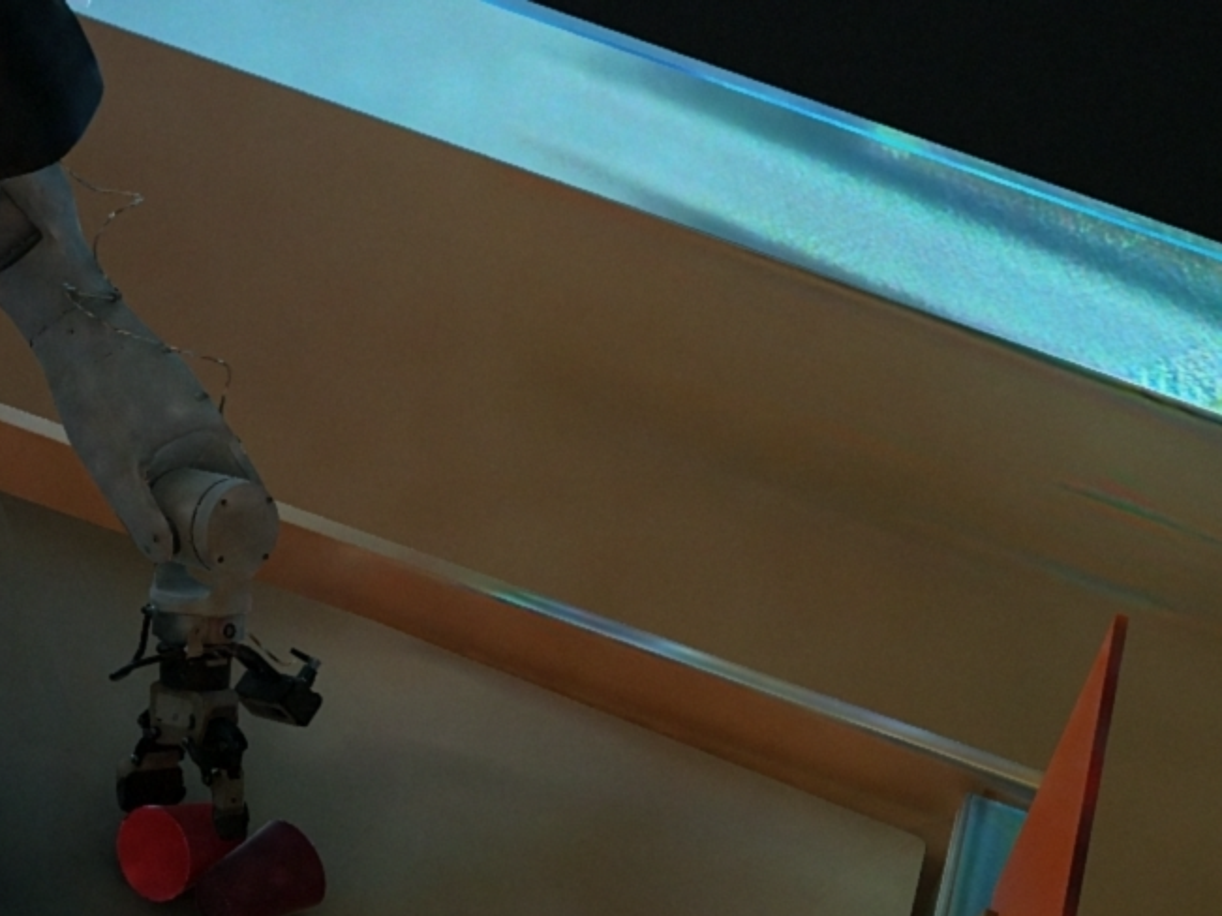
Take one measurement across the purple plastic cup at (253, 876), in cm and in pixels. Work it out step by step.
Real size ≈ 6.6 cm
Endpoints: (233, 850), (284, 915)
Size in the image = √((284 − 233)² + (915 − 850)²) = 83 px
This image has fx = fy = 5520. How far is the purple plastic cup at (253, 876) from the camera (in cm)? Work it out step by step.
Distance = focal length × real size ÷ size in the image = 5520 × 6.6 ÷ 83 = 438.9 cm
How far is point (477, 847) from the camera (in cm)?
459.0
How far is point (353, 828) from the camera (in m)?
4.563
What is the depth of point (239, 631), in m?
4.376
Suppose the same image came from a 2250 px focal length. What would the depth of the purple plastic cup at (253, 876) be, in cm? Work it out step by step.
Distance = focal length × real size ÷ size in the image = 2250 × 6.6 ÷ 83 = 178.9 cm
